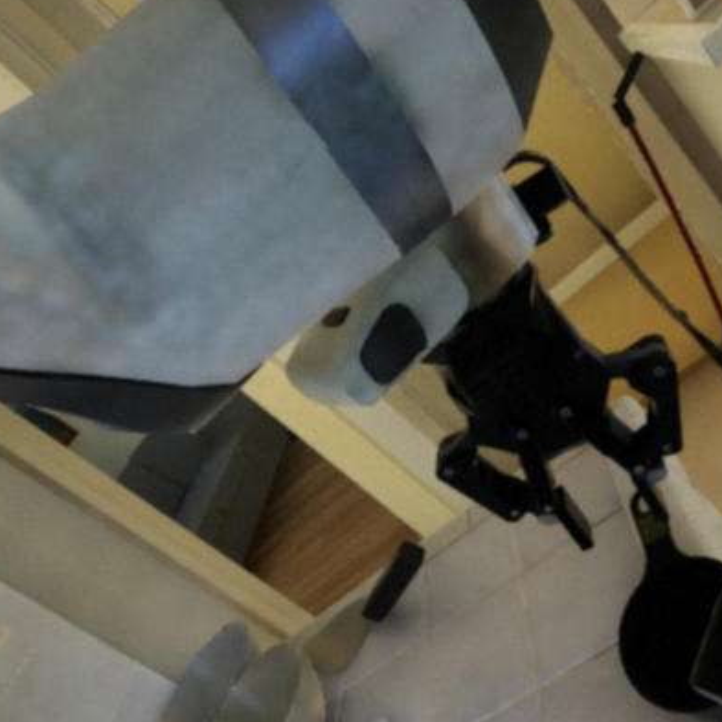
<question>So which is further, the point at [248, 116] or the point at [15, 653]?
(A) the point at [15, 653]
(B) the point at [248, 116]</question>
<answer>A</answer>
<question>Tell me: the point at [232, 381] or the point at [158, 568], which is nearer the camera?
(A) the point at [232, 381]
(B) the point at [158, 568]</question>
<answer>A</answer>
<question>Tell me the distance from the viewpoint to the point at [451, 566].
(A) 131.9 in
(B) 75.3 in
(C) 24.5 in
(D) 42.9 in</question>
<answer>C</answer>
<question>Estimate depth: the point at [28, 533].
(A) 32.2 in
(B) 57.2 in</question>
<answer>A</answer>
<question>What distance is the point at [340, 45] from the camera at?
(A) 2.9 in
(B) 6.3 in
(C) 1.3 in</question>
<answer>B</answer>
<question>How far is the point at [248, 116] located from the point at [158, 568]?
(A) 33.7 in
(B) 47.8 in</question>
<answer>A</answer>
